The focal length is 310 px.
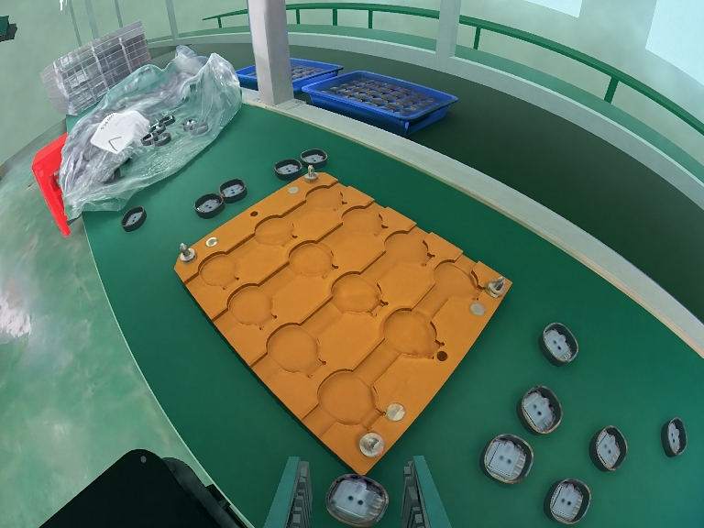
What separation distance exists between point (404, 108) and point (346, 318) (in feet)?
1.273

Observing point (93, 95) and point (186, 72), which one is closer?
point (186, 72)

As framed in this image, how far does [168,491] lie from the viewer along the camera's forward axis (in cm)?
35.2

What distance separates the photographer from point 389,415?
136 mm

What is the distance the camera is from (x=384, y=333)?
16.9 centimetres

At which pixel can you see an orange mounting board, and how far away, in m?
[322,265], 0.201 m

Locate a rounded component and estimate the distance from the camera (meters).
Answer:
(365, 492), 0.121 meters

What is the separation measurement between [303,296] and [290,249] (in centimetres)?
4.0

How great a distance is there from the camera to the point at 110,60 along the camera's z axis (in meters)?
0.584

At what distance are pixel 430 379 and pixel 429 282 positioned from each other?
62 millimetres

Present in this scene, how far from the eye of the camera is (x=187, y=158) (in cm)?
31.2

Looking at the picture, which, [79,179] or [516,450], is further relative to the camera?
[79,179]

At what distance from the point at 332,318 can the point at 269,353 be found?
0.041m

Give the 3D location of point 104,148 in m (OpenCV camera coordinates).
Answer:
(-0.338, -0.157, 0.310)

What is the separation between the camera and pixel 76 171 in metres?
0.288

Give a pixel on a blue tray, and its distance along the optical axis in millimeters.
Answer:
[405,122], 395 millimeters

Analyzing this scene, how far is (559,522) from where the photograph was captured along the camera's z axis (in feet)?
0.317

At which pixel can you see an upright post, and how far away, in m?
(277, 74), 0.362 m

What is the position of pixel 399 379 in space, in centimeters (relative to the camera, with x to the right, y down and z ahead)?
(2.4, 5.8, 14.9)

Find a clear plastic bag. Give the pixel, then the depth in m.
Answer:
(118,173), 0.300 m

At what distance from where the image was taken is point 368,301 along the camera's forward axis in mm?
183

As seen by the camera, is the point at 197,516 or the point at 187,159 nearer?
the point at 187,159
